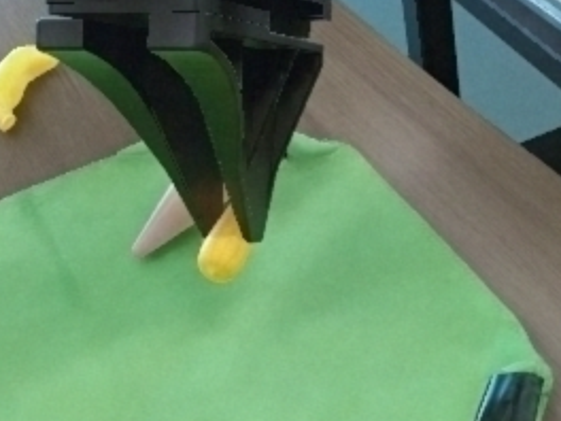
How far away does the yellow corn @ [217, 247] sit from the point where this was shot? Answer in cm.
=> Roughly 46.3 cm from the viewpoint.
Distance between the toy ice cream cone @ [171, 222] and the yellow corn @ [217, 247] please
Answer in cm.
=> I'd say 7.4 cm.
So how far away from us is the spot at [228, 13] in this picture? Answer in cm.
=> Roughly 38.9 cm.
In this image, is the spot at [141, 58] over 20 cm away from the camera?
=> Yes
